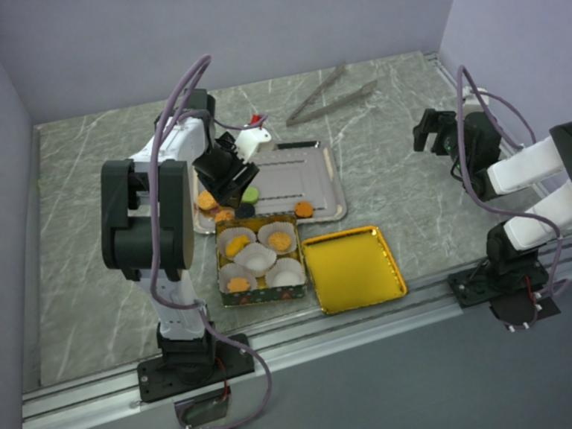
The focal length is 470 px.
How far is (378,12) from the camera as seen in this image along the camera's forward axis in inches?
50.84

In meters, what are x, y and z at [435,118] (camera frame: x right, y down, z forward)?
(0.306, -0.196, 0.970)

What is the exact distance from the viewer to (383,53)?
1407 mm

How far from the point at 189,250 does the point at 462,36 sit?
1147mm

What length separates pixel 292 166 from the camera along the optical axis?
3.761 feet

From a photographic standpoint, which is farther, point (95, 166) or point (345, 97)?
point (345, 97)

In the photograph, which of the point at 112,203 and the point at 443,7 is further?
the point at 443,7

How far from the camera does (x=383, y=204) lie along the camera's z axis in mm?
1079

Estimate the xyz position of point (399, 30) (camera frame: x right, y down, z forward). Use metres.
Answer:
(0.327, -0.528, 1.360)

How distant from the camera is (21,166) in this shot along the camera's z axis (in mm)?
1081

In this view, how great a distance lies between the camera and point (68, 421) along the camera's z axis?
791mm

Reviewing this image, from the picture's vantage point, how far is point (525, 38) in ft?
3.713

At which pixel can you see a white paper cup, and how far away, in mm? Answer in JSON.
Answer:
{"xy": [282, 226], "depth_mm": 1014}

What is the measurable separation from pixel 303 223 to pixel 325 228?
5.0cm

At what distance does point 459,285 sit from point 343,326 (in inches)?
9.52

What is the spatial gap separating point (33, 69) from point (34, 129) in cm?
16.3

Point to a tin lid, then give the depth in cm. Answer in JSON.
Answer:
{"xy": [348, 268], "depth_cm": 97.6}

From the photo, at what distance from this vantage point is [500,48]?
48.12 inches

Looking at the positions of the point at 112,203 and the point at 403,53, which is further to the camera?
the point at 403,53
